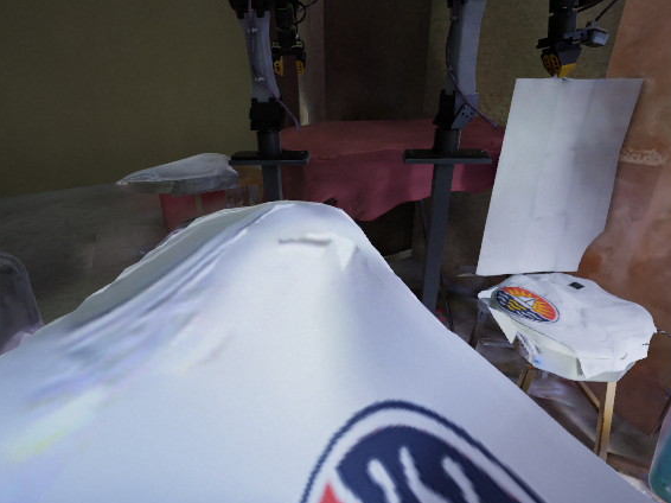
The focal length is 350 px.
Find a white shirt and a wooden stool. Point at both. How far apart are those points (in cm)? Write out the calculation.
White shirt: pixel (547, 178), depth ≈ 98.5 cm
Wooden stool: pixel (606, 390), depth ≈ 92.2 cm
Offset across the image ≈ 57.8 cm
Depth offset = 98.5 - 92.2 = 6.3 cm
Total distance = sqrt(offset across the image^2 + depth offset^2) = sqrt(57.8^2 + 6.3^2) = 58.1 cm
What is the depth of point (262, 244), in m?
0.21
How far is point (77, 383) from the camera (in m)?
0.14
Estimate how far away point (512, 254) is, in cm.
106.3
